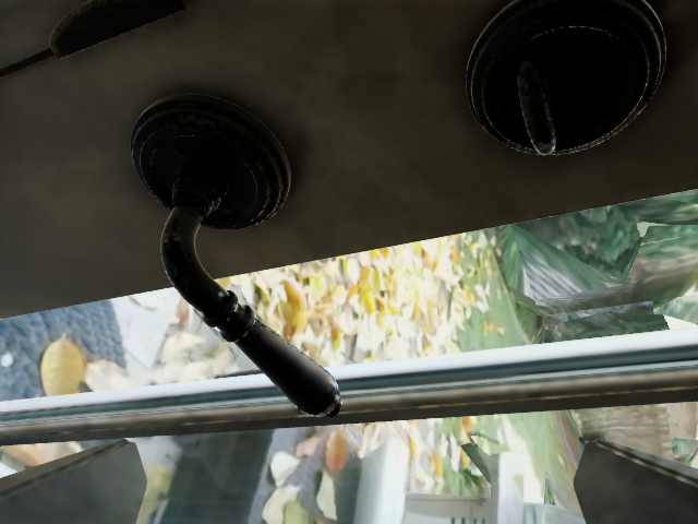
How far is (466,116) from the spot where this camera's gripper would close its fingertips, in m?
0.155

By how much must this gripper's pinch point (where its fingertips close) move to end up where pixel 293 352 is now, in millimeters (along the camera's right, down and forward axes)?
(-25, 4, 151)

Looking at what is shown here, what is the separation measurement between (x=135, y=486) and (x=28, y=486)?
3.3cm

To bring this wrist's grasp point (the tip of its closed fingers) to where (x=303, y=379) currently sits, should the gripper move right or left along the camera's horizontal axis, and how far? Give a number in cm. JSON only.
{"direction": "left", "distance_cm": 2.1}

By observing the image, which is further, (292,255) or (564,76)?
(292,255)

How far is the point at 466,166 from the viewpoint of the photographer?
9.44 inches

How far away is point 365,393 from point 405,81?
0.235 meters

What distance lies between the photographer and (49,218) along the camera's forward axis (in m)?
0.305

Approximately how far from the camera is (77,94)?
0.802 ft

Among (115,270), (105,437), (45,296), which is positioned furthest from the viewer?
(105,437)

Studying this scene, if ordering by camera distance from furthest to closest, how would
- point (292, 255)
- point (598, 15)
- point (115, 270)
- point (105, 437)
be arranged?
point (105, 437) > point (115, 270) > point (292, 255) > point (598, 15)

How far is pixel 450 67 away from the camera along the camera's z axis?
0.689ft

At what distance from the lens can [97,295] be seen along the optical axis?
1.142ft

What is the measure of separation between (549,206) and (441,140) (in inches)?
2.15

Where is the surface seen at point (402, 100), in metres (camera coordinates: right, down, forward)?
(0.020, -0.059, 0.223)

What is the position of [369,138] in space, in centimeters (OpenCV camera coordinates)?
(0.8, -4.8, 23.7)

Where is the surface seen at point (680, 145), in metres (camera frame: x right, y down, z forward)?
(0.119, -0.042, 0.218)

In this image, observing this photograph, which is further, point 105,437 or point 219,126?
point 105,437

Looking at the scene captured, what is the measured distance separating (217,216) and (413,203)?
0.086 m

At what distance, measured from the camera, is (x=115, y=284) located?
13.28 inches

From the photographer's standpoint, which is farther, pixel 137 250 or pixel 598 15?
pixel 137 250

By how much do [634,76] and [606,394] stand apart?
0.206 meters

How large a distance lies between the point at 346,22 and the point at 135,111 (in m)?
0.098

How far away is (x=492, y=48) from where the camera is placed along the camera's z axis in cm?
19.1

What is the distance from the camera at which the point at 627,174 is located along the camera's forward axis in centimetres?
23.0

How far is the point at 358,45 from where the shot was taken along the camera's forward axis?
209 millimetres

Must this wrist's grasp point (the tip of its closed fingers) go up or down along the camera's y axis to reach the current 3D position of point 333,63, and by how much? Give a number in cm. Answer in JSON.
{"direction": "up", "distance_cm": 10.4}
